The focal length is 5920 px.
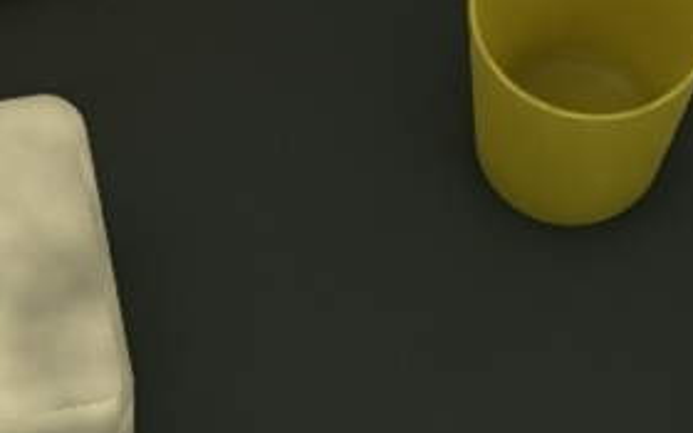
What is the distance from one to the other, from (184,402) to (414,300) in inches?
2.98

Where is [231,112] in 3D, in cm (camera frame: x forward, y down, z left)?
(178.4, -3.1, 3.5)

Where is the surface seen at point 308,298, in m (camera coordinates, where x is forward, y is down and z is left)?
(1.762, 0.024, 0.011)

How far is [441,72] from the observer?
179.1cm

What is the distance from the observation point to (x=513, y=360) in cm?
175.7

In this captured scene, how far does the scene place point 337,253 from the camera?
176.8 centimetres

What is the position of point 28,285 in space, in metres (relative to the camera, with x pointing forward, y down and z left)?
(1.642, 0.019, 0.088)

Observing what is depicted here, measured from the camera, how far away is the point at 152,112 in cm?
178.3

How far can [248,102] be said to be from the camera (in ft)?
5.856

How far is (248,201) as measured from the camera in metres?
1.773

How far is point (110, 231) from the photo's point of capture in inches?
69.60

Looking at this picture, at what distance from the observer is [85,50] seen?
1.789m

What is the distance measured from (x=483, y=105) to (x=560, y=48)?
0.233ft

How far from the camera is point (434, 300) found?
176.3cm

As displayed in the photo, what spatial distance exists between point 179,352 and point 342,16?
120 millimetres
